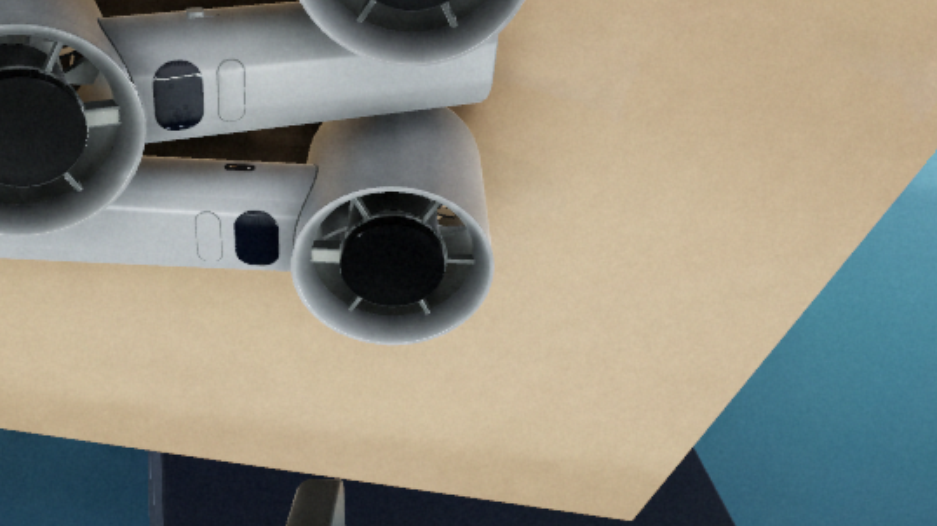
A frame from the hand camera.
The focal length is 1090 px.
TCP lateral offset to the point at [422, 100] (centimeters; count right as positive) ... -3.6
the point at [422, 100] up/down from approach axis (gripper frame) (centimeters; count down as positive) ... -5.3
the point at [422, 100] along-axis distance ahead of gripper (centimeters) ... 15.6
